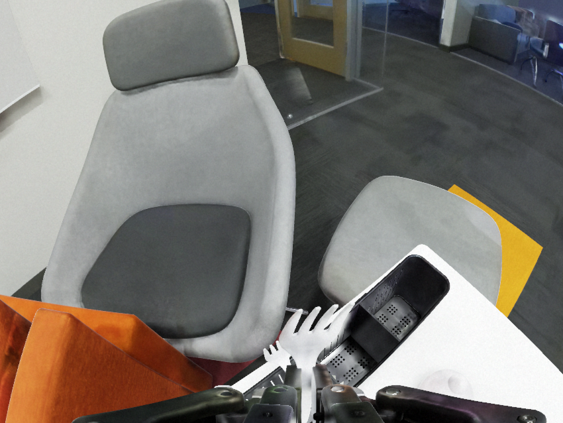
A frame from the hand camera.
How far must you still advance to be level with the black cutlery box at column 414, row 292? 227 mm
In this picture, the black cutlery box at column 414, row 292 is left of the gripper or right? right
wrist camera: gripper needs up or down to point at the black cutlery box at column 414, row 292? up
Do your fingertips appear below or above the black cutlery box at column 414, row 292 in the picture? below
